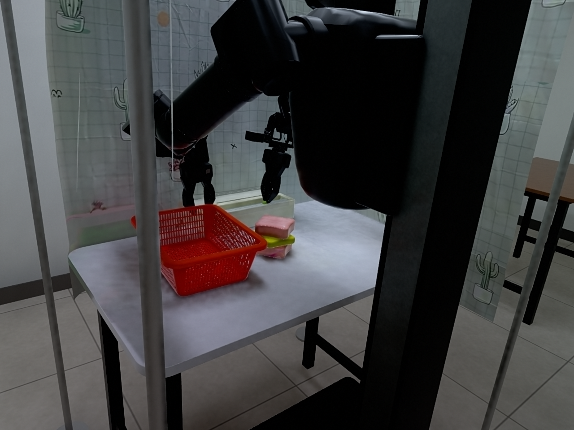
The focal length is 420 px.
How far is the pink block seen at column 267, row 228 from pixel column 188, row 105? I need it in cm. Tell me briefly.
Roughly 50.3 centimeters in a straight line.
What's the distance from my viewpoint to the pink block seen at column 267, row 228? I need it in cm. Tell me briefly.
About 114.8 centimeters from the camera.
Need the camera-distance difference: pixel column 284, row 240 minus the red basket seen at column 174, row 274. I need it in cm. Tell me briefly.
24.1 centimeters behind.
